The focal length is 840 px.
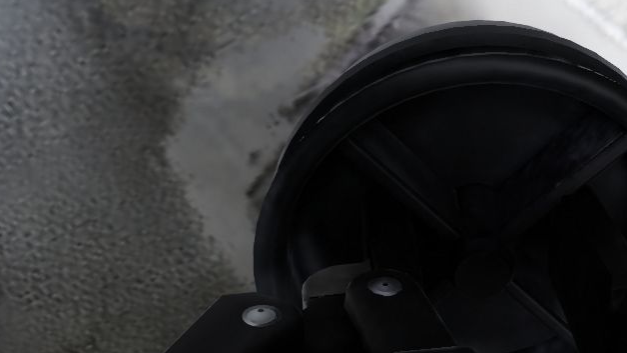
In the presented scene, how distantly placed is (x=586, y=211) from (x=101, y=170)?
140 mm

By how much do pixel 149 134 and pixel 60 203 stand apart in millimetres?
34

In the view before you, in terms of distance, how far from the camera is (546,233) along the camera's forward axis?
0.172 meters

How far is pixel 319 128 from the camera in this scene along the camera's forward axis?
143 millimetres

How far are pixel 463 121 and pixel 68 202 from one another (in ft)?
0.419

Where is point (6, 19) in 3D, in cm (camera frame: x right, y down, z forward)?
(-7.7, -3.9, 21.5)

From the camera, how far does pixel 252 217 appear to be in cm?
24.4

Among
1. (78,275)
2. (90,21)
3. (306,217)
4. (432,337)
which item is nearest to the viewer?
(432,337)

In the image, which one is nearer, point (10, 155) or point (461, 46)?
point (461, 46)

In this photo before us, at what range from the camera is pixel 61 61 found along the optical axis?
221 millimetres

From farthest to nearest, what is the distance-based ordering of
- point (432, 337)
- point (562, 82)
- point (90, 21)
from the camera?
1. point (90, 21)
2. point (562, 82)
3. point (432, 337)

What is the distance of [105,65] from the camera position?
222 mm

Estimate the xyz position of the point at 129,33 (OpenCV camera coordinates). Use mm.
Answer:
(-47, -37, 218)

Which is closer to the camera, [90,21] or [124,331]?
[90,21]

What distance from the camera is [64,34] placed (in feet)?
0.714

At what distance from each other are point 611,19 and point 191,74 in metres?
0.111

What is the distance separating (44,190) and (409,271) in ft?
0.454

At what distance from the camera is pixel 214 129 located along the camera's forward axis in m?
0.232

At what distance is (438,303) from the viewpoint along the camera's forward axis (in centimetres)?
18.1

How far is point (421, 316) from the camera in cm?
11.6

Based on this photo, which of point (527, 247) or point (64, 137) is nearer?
point (527, 247)

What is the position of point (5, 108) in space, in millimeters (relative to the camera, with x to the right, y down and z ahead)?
(-81, -18, 226)

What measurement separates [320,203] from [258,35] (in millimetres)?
68
